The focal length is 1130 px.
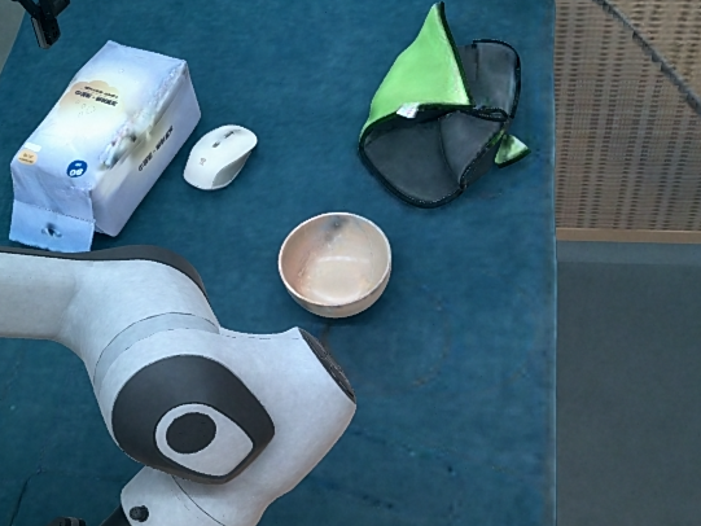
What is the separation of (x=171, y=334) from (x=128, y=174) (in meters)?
0.568

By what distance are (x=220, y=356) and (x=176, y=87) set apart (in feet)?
2.084

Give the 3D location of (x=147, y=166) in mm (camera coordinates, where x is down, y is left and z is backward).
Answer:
(-109, 231, -1288)

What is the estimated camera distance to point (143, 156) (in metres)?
1.274

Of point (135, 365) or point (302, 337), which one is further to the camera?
point (302, 337)

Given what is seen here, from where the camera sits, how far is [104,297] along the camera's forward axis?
0.778 m

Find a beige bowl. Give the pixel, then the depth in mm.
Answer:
(337, 250), 1232 mm

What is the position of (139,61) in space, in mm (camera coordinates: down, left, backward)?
(-231, 242, -1301)

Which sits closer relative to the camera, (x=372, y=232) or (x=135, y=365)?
(x=135, y=365)

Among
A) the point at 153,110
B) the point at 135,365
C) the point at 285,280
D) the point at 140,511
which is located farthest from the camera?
the point at 153,110

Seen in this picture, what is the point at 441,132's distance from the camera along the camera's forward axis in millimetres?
1319

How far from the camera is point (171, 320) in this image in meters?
0.741

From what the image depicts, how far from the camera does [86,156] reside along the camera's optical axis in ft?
3.998

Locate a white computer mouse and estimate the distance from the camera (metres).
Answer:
[219,148], 1.309 metres

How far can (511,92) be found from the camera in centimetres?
135.6

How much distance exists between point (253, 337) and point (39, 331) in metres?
0.151

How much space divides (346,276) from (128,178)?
0.269 m

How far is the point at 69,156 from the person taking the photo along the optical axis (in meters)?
1.222

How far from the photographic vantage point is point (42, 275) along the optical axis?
76.8 cm
